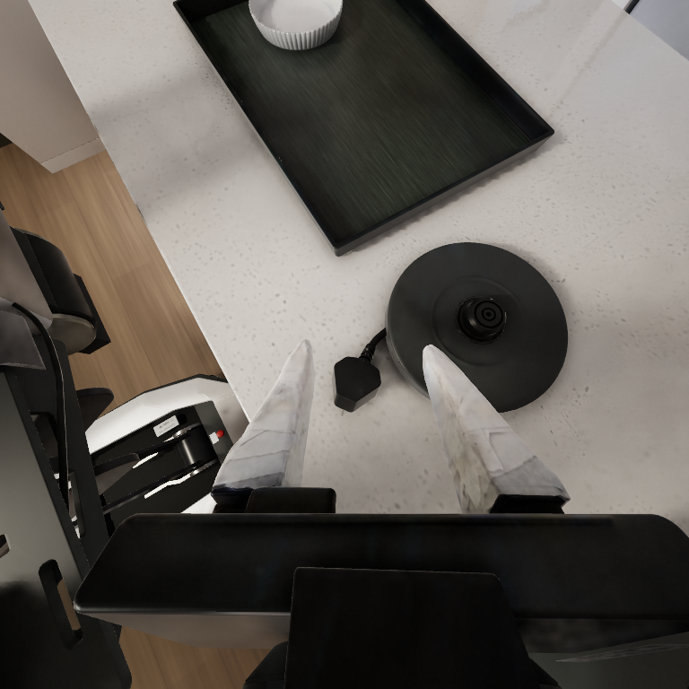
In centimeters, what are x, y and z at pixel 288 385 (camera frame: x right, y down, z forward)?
(-2.2, 1.6, 10.0)

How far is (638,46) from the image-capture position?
0.943 feet

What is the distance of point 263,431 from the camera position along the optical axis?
7.9cm

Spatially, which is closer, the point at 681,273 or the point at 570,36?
the point at 681,273

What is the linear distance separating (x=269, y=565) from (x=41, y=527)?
0.226m

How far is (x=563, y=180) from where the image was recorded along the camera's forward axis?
24.6 centimetres

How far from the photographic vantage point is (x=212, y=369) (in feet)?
3.490

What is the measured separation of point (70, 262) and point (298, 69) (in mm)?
1530

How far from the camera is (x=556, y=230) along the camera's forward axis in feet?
0.768

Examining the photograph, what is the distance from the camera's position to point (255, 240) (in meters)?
0.231

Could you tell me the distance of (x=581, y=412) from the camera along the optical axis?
0.650 ft

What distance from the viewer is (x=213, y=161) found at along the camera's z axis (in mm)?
251

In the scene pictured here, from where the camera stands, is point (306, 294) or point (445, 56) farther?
point (445, 56)

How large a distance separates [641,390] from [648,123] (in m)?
0.287

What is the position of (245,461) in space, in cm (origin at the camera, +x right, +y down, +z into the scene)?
(-2.8, 3.3, 7.0)

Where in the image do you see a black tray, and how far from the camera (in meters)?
(370, 163), 0.245 meters

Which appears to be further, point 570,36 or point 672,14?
point 672,14

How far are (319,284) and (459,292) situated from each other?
11.6cm
